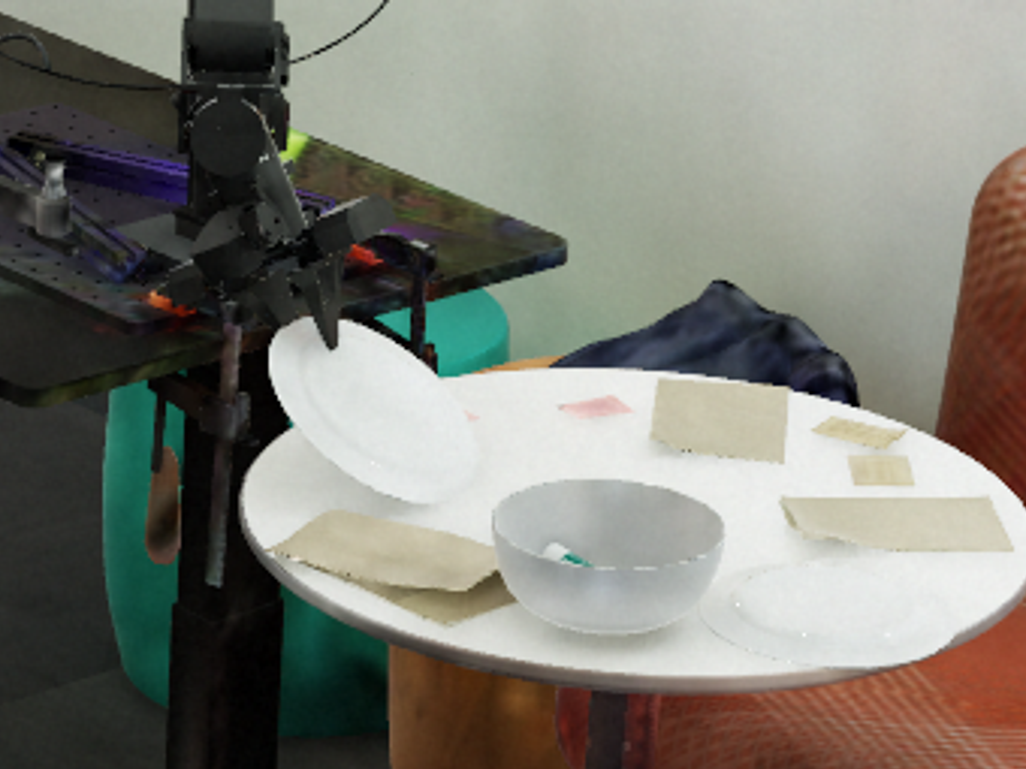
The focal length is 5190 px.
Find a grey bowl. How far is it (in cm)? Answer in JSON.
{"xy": [656, 568], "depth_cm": 367.1}
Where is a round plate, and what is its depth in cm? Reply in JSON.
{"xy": [357, 399], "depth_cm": 394.7}
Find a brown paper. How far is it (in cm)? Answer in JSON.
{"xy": [755, 429], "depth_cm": 411.6}
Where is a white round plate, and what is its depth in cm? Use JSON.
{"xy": [855, 604], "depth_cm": 377.6}
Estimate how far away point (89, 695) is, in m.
5.262
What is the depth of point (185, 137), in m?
4.237
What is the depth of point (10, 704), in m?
5.230
